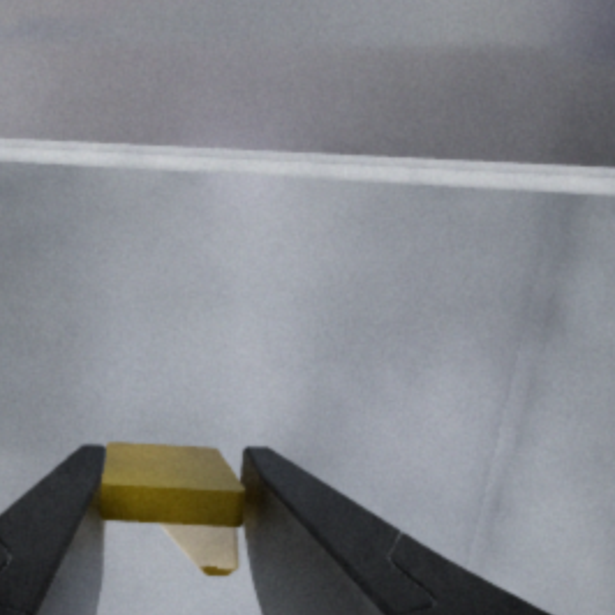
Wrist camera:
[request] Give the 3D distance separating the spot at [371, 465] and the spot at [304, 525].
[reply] 3 in
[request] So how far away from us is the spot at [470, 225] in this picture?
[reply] 5 in
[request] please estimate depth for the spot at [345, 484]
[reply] 6 in
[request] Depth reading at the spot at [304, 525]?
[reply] 3 in
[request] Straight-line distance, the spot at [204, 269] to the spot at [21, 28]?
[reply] 4 in
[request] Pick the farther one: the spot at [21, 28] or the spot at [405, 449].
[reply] the spot at [405, 449]
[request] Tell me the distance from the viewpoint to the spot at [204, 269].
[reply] 5 in
